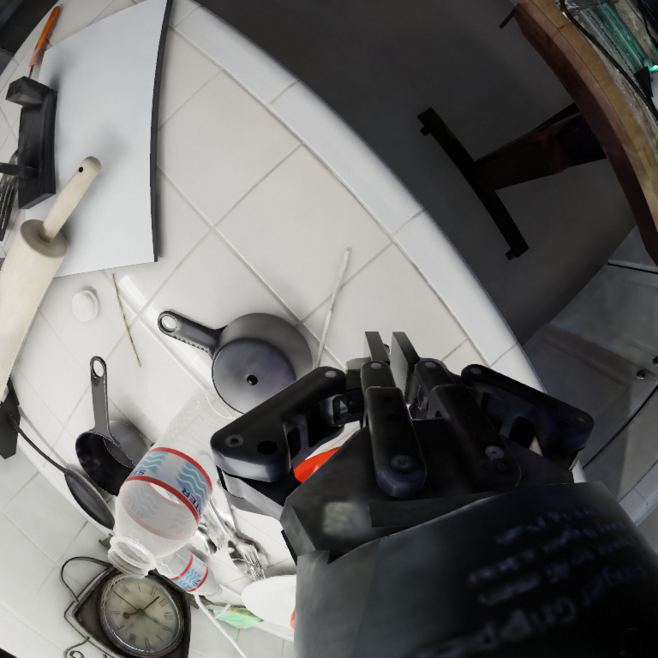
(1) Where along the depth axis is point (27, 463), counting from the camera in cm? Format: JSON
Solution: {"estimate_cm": 32.3}
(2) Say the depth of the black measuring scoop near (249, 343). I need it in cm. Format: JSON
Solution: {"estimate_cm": 23.9}
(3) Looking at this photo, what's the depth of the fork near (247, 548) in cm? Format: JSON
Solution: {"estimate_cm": 34.5}
